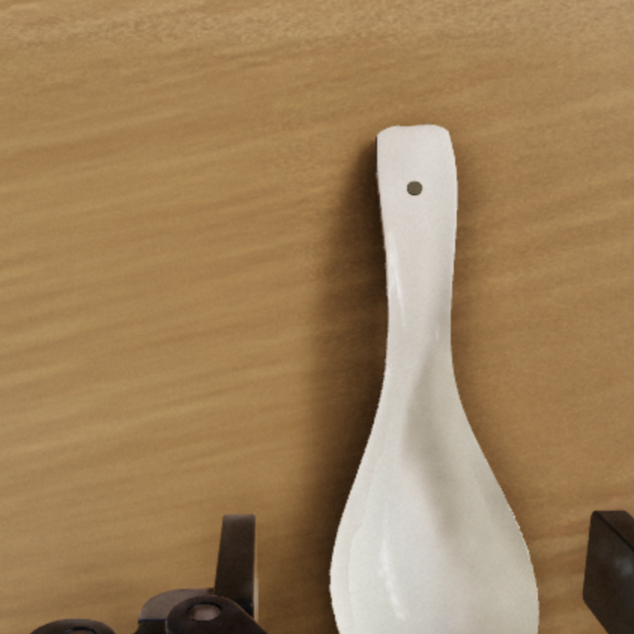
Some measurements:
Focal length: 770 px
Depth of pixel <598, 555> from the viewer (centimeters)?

15.7 centimeters

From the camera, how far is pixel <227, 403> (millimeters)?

189 millimeters

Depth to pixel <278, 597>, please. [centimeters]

17.9 centimeters

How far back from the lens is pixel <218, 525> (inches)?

7.2 inches

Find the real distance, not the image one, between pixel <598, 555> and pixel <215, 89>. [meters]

0.143 meters

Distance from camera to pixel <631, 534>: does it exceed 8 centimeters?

yep

